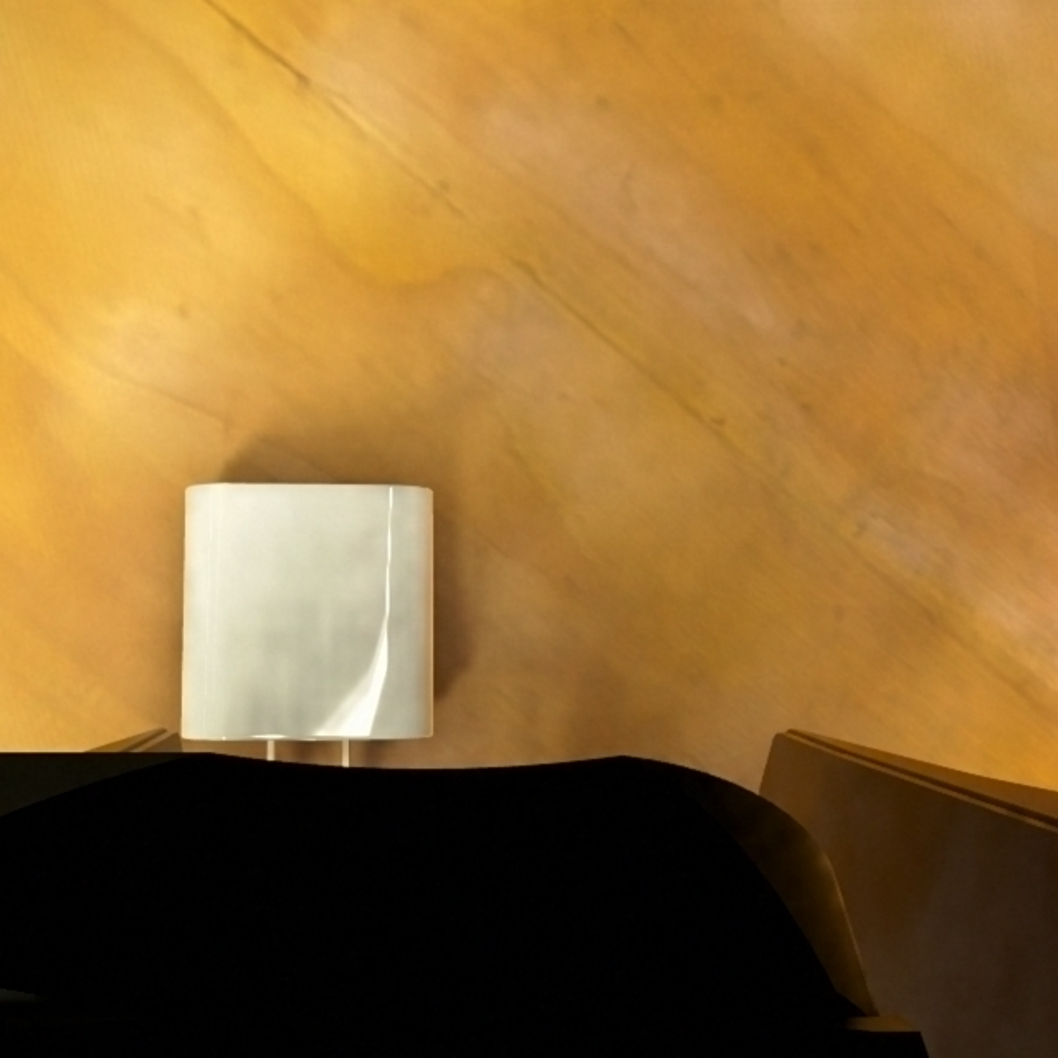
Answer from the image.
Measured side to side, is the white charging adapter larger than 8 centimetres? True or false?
false
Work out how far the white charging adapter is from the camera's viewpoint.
around 19.2 centimetres
